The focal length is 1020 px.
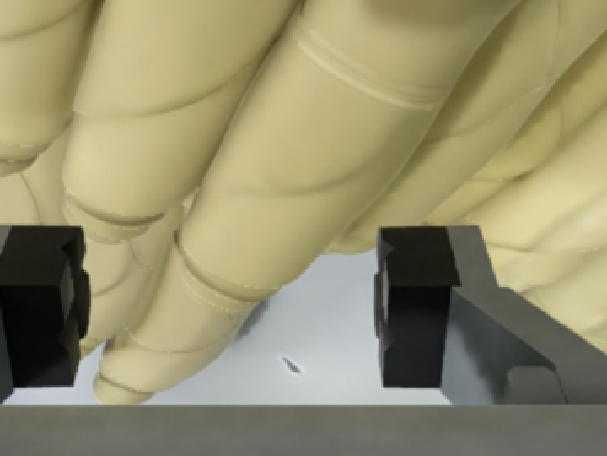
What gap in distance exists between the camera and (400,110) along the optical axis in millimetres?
190

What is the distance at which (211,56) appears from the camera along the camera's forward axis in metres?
0.194

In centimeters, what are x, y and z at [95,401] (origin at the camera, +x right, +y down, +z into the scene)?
(-10.3, 8.5, 50.5)

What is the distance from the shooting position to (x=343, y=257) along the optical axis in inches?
13.98

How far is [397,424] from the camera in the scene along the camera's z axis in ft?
0.329

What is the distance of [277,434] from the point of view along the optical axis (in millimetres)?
98

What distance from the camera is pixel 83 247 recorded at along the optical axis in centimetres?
14.9

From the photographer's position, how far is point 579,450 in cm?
9.7

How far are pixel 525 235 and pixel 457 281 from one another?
143 mm

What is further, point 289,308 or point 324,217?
point 289,308

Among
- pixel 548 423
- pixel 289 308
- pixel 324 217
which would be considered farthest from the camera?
pixel 289 308

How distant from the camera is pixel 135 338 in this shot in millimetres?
398

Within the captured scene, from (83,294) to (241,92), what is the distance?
0.238ft

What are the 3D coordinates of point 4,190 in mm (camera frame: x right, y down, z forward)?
(-104, -13, 350)

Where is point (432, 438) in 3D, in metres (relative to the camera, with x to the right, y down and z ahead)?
(0.012, 0.020, 0.098)

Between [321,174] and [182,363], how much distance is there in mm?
209

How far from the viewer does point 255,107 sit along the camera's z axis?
20.4 cm

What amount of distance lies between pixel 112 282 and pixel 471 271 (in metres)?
0.249

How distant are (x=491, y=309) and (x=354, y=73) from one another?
0.069 metres

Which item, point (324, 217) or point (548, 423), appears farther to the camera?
point (324, 217)

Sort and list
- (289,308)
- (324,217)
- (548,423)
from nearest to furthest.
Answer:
(548,423), (324,217), (289,308)

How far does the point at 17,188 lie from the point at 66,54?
0.459 feet
